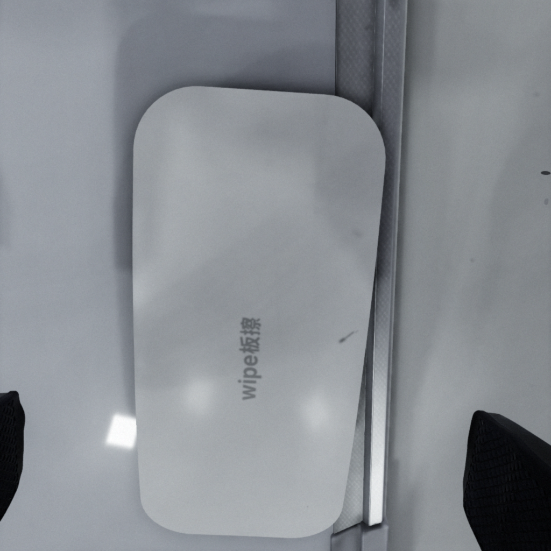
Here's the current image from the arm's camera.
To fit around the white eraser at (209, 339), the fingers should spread 5.9 cm.
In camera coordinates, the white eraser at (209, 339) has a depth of 12.7 cm.
